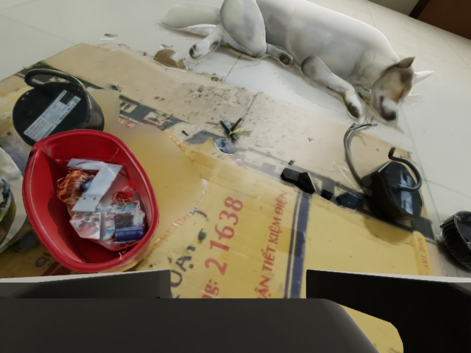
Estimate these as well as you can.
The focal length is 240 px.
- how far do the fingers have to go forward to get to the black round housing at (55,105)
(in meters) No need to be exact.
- About 0.26 meters, forward only.
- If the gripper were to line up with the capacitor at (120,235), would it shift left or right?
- Hmm, left.
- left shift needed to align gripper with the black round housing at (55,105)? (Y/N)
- Y
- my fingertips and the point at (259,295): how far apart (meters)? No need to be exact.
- Roughly 0.25 meters.
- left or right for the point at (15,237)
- I'm going with left.
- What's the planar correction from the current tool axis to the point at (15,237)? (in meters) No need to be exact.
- The in-plane displacement from the gripper axis to the point at (15,237) amounts to 0.29 meters to the left and 0.03 meters down.
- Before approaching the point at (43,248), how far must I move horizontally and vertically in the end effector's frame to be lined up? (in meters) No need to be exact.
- The sideways and vertical offset from the gripper's axis to the point at (43,248) is 0.25 meters to the left and 0.05 meters down.
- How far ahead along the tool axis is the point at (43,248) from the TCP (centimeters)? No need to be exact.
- Still 20 centimeters.
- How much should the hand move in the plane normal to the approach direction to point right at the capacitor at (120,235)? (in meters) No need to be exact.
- You'd move 0.15 meters to the left and 0.03 meters down.
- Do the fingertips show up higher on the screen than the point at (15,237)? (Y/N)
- N.
